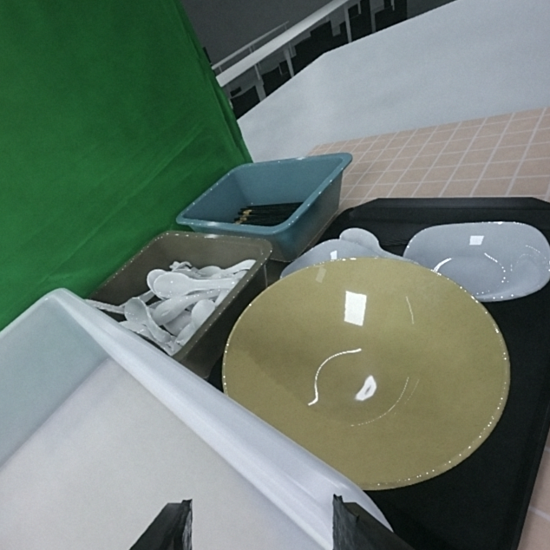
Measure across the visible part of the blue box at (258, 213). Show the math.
Physical span ≈ 30.6 cm
Edge pixels: (178, 223), (339, 204)
Span in pixels = sqrt((339 - 178)^2 + (223 - 204)^2) = 162 px
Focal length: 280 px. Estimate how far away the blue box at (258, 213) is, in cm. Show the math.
Distance from the camera = focal length * physical span / span in pixels = 280 * 30.6 / 162 = 52.9 cm
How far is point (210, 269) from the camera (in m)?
0.511
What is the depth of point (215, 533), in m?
0.255
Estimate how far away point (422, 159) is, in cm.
53.5
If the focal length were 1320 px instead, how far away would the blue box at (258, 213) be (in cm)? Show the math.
Distance from the camera = focal length * physical span / span in pixels = 1320 * 30.6 / 162 = 249.3 cm
